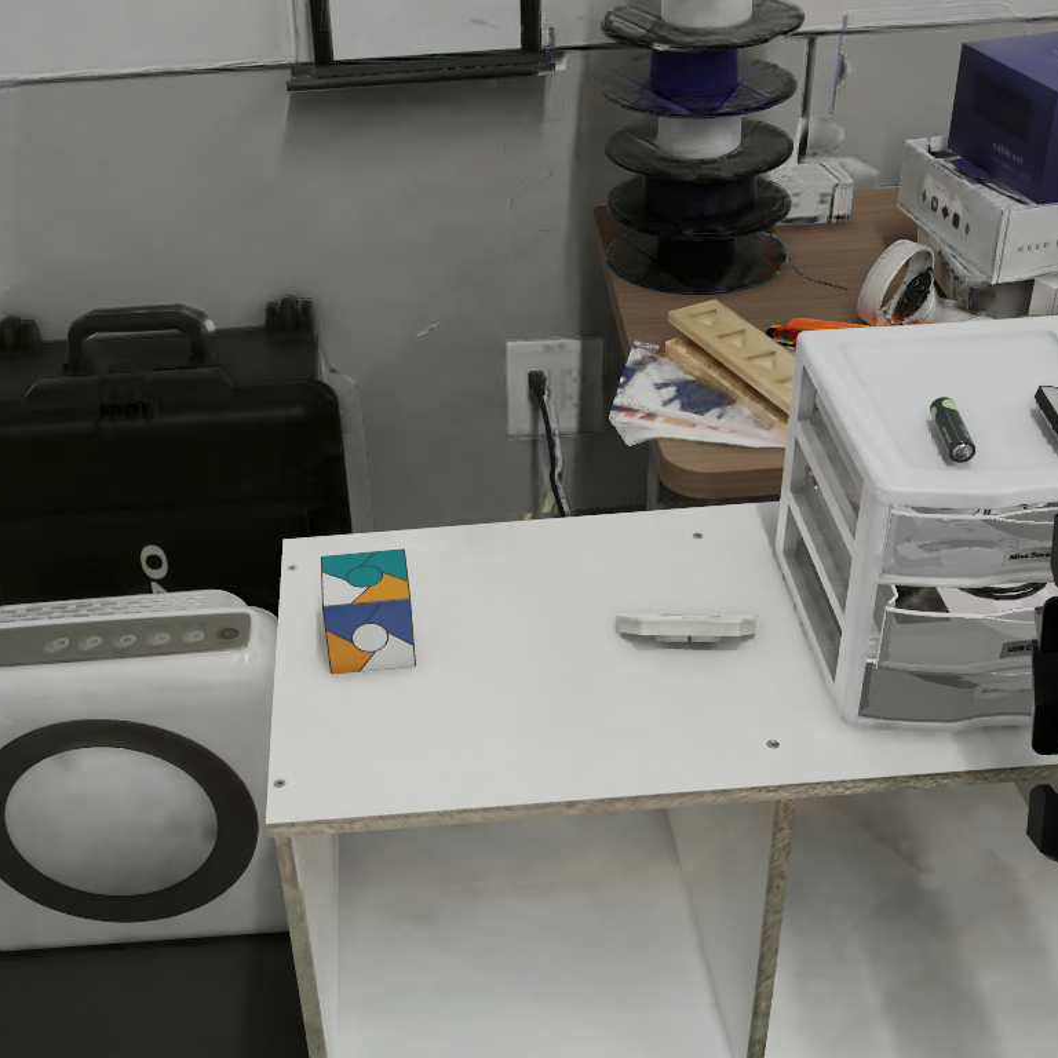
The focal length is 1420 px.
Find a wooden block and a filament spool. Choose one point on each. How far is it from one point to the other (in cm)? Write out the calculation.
Wooden block: pixel (747, 365), depth: about 131.9 cm
Filament spool: pixel (707, 214), depth: about 154.1 cm
Gap across the image: about 19.0 cm
Depth gap = 154.1 - 131.9 = 22.2 cm
Straight-line distance = sqrt(gap across the image^2 + depth gap^2) = sqrt(19.0^2 + 22.2^2) = 29.2 cm
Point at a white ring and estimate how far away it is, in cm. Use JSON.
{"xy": [926, 309], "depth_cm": 141.7}
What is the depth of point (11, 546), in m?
1.790
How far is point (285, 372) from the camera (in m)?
1.781
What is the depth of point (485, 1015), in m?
1.073
